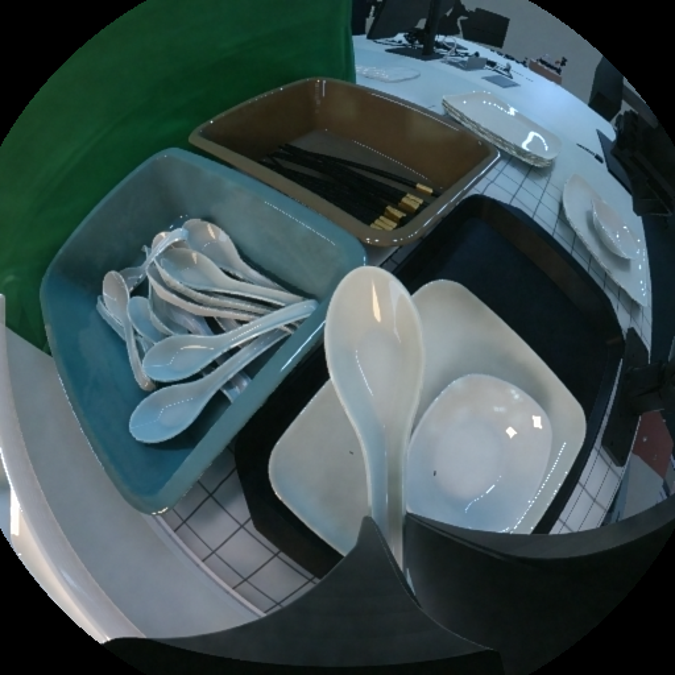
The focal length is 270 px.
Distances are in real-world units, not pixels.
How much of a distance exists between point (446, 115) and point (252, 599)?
78.8 cm

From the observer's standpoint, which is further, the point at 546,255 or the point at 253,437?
the point at 546,255

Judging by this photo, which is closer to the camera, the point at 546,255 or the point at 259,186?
the point at 259,186

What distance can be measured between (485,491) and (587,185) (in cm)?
59.5

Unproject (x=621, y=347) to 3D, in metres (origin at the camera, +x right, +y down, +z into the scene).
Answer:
(0.371, 0.013, 0.206)

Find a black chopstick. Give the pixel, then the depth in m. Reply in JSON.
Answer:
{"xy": [413, 183], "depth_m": 0.282}

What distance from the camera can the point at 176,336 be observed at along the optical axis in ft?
0.657

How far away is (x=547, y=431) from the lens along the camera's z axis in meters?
0.162

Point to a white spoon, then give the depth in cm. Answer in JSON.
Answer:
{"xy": [361, 342], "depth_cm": 11.5}

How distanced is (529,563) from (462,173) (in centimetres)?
34.3

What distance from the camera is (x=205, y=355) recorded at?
0.687 ft

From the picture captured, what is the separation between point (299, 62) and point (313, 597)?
1.678 feet

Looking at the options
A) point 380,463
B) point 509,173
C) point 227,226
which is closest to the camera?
point 380,463

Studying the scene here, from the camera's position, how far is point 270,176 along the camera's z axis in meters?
0.180

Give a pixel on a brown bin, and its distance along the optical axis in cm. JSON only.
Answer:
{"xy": [248, 125], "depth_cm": 26.0}

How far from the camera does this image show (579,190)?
12.29 inches

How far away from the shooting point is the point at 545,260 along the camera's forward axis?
24.7 cm

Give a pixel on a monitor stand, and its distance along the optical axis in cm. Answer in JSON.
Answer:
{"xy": [427, 53], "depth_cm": 53.5}

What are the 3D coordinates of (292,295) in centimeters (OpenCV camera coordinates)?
(-3.7, -3.4, 21.5)

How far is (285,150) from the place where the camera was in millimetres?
308

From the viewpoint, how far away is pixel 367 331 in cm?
11.5
